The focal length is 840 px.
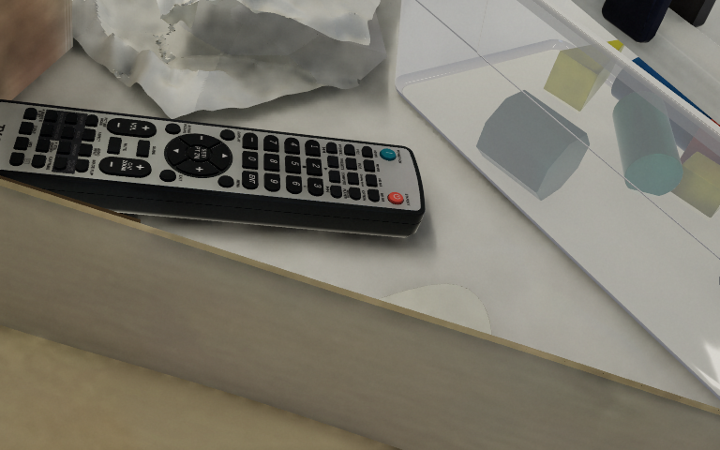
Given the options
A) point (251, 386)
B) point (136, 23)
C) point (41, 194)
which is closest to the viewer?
point (41, 194)

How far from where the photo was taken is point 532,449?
17.9 centimetres

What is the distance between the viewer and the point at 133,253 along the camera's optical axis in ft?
0.542

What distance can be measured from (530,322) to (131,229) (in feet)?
0.829

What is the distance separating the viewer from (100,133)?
1.228ft

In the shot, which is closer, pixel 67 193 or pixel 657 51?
pixel 657 51

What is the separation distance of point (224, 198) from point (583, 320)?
173mm

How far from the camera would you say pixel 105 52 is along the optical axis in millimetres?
443

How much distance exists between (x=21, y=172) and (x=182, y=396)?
0.197 metres

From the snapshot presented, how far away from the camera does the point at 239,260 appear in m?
0.161

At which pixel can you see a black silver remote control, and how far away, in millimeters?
[63,156], 359 millimeters

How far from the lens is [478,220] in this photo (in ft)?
1.384

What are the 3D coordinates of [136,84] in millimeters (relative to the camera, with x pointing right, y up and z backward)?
(-118, 74, -441)

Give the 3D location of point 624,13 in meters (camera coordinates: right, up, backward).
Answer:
(0.095, 0.076, -0.301)

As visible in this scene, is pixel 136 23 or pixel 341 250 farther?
pixel 136 23

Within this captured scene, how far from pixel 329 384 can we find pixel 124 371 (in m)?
0.047

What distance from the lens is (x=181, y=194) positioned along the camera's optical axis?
361 millimetres

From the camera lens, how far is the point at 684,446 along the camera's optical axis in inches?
6.62
